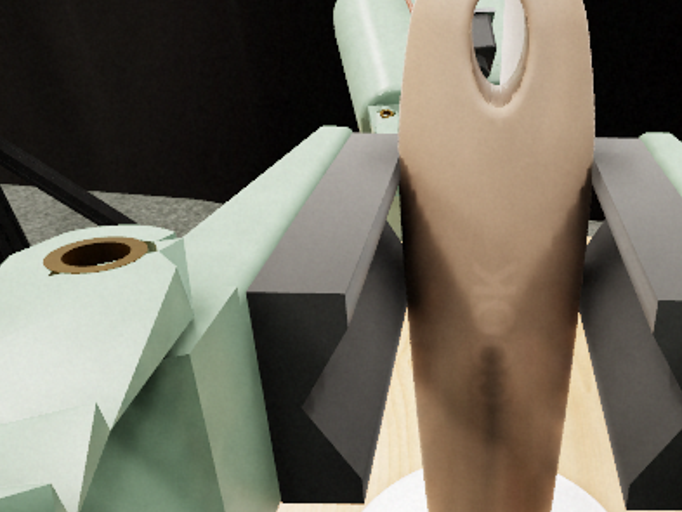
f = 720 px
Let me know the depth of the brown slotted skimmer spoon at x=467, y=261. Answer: 8.7 centimetres, roughly.
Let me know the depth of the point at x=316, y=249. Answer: 6.4 centimetres, roughly.
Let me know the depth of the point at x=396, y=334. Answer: 8.7 centimetres, roughly.
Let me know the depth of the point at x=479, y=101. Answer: 8.1 centimetres, roughly.
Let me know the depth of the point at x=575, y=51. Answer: 8.0 centimetres, roughly.
